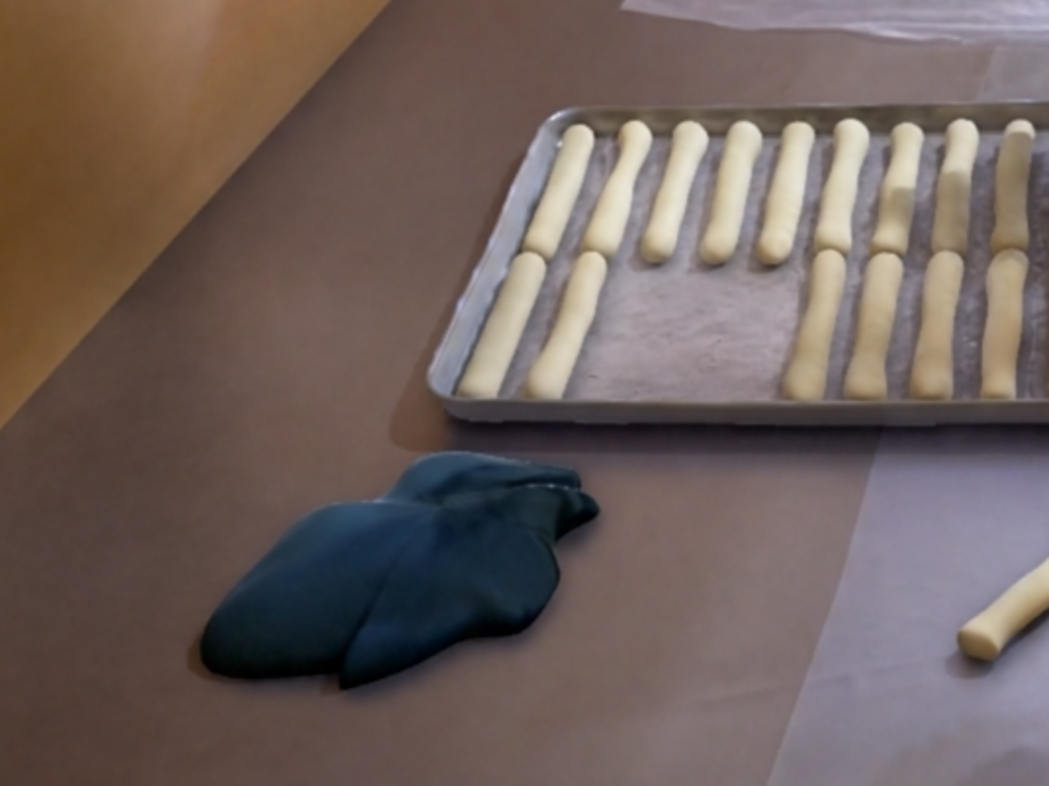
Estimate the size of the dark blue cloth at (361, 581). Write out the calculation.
Actual size ≈ 30.1 cm
Edges: (201, 635), (598, 503)
Size in pixels = √((598 - 201)² + (635 - 503)²) = 418 px
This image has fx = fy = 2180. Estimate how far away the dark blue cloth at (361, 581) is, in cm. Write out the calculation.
Depth = focal length · actual size / size in pixels = 2180 · 30.1 / 418 = 157.0 cm
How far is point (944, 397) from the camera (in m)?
1.707
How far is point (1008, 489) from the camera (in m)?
1.643
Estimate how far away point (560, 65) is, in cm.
227.9
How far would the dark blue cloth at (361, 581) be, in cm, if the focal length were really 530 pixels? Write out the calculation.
Depth = focal length · actual size / size in pixels = 530 · 30.1 / 418 = 38.2 cm
